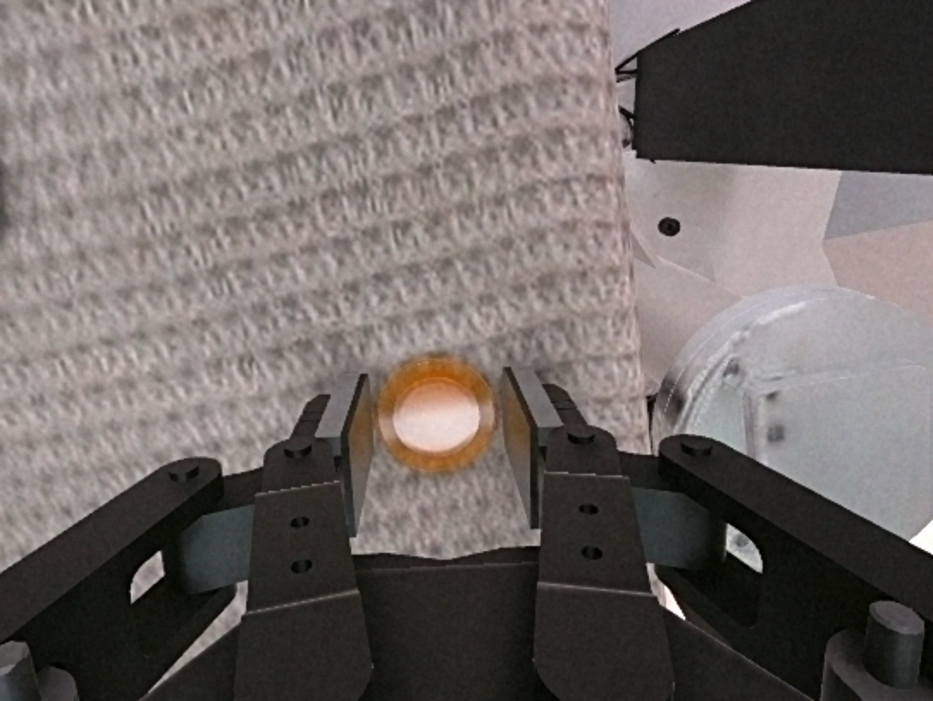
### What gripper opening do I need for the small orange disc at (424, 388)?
2.9 cm

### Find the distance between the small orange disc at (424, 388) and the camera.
15.2 cm

